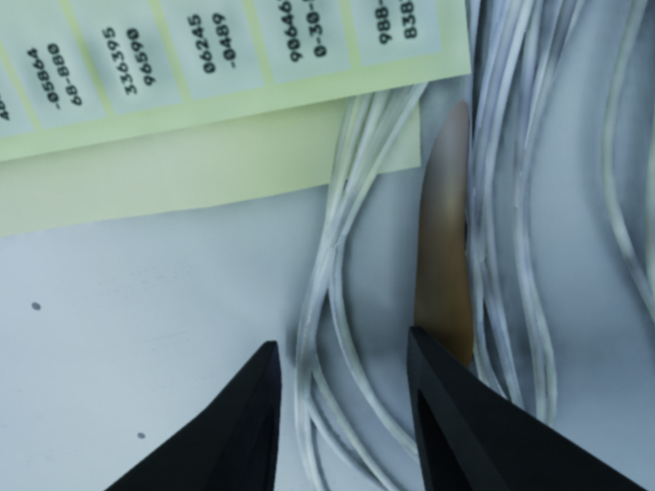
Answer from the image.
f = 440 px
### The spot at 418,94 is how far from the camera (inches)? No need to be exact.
~3in.

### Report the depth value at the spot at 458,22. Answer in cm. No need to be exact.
~8cm.

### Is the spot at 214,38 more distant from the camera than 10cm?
No.

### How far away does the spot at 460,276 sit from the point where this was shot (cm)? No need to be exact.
~10cm.

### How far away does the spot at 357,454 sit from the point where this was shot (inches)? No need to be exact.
~5in.

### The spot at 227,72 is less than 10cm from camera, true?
Yes.

